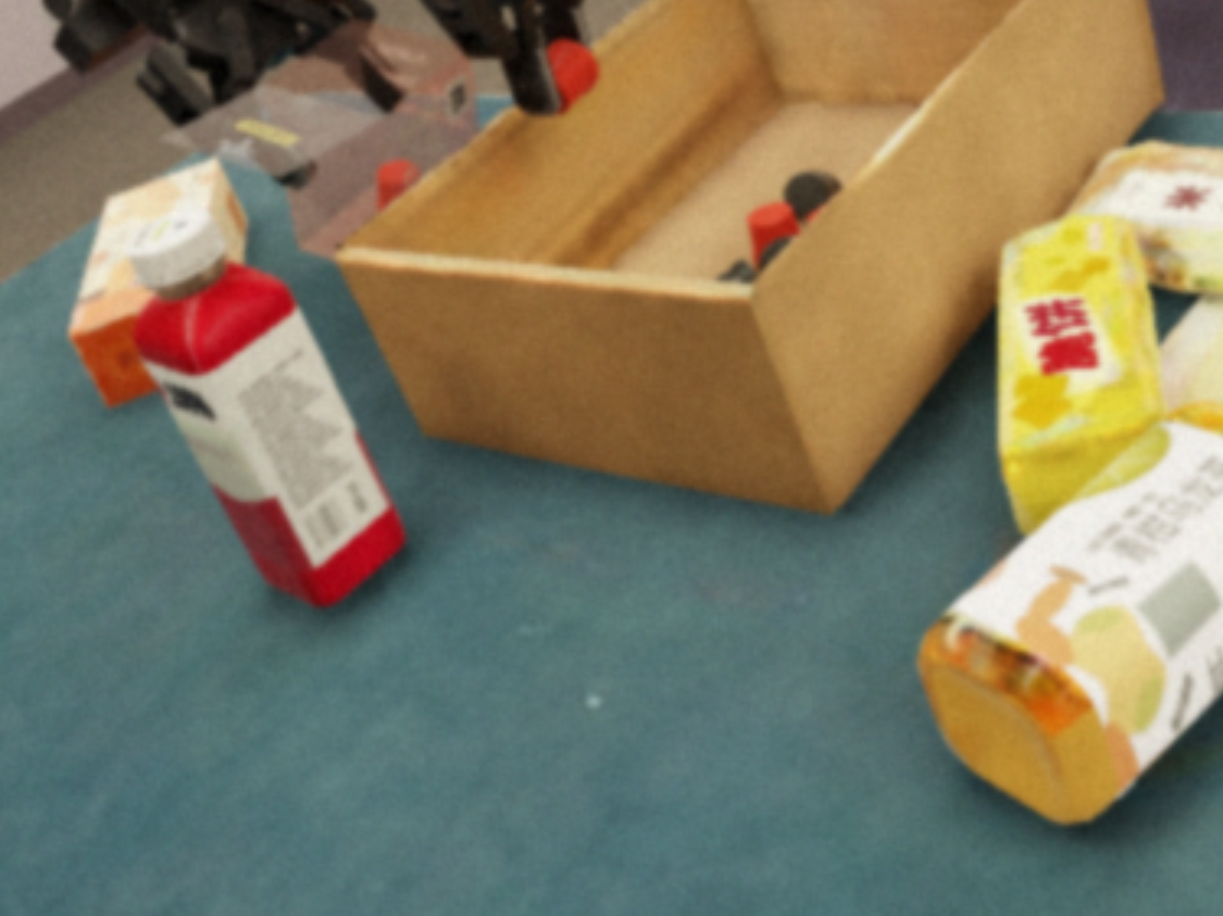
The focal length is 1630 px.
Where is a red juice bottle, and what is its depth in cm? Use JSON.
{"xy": [187, 334], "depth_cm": 67.9}
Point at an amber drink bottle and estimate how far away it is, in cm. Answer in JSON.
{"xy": [1038, 709], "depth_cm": 48.6}
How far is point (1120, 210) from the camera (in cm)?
76.3
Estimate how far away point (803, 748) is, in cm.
57.9
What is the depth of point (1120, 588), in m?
0.506
